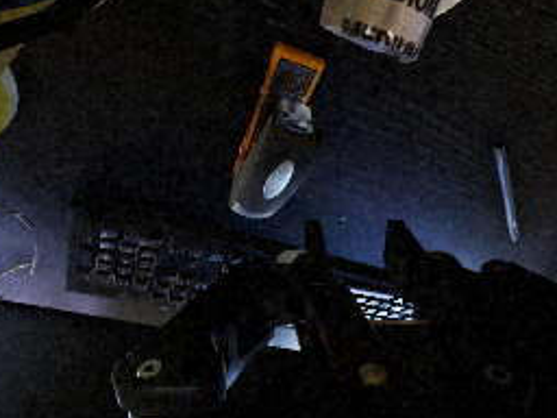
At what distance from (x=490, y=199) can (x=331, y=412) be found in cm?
34.8

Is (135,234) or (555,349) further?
(135,234)

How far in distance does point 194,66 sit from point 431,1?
0.506 feet

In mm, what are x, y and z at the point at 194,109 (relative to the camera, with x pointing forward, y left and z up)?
(284, 60, 72)

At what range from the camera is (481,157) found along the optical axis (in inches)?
12.25

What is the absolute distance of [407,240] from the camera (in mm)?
143

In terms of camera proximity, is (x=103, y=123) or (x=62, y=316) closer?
(x=103, y=123)

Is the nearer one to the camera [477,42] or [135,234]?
[477,42]

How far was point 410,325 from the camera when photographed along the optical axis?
94 millimetres

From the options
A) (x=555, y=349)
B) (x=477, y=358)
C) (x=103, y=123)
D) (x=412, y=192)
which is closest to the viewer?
(x=477, y=358)

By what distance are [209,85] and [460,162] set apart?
21.6 centimetres

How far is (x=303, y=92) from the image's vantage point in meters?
0.257

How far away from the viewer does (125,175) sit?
339mm

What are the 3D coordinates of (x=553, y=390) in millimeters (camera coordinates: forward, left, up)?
(72, -58, -38)

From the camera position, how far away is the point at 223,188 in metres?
0.349

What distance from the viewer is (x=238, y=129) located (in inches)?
11.67

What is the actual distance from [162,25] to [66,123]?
0.387 ft

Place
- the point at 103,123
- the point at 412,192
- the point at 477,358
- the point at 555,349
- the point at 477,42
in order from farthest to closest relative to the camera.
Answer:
the point at 412,192 > the point at 103,123 > the point at 477,42 > the point at 555,349 > the point at 477,358

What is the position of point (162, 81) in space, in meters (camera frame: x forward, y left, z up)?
(0.267, 0.079, 0.086)

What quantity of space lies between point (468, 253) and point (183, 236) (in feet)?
1.074

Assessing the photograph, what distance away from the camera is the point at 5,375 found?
31.6 centimetres

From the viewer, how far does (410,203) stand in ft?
1.179

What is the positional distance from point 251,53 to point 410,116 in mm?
126
